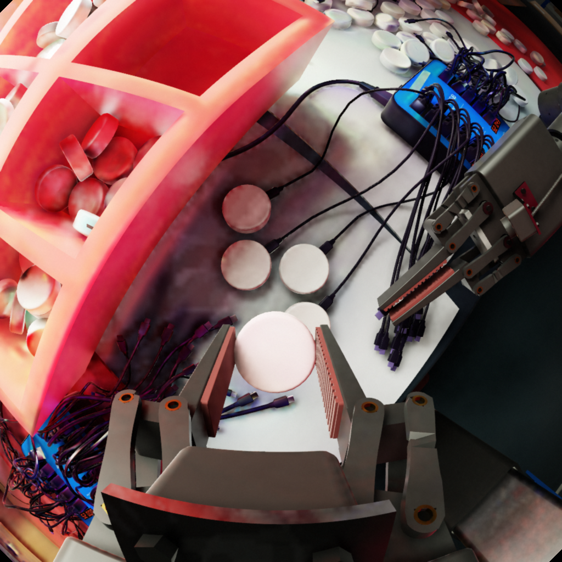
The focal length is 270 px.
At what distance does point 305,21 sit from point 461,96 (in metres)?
0.249

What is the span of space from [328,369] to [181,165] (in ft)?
0.502

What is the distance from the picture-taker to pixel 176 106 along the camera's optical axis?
14.4 centimetres

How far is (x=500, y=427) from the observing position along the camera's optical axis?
1.026 meters

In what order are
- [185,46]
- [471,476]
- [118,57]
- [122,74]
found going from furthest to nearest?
[471,476]
[185,46]
[118,57]
[122,74]

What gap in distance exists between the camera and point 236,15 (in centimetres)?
16.9

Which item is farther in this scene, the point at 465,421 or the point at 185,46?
the point at 465,421

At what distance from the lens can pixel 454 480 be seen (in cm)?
29.8

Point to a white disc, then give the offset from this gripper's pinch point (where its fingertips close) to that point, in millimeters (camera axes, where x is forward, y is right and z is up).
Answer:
(300, 259), offset (96, 22, 58)

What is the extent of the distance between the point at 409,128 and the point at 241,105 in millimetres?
210

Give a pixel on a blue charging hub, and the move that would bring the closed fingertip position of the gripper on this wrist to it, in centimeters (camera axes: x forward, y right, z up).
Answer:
(66, 455), offset (-0.8, -19.6, -12.5)

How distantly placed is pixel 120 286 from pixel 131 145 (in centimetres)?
13.8

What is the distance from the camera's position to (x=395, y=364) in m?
0.268

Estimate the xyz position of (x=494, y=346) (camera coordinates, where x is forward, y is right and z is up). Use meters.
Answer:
(1.037, 1.090, -0.332)

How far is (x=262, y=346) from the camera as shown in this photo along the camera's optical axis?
0.151m

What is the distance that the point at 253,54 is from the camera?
0.149 m

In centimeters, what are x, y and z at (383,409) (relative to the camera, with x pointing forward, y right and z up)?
(7.9, 3.4, -4.3)

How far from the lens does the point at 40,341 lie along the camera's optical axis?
0.135 metres

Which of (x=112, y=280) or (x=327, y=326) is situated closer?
(x=327, y=326)
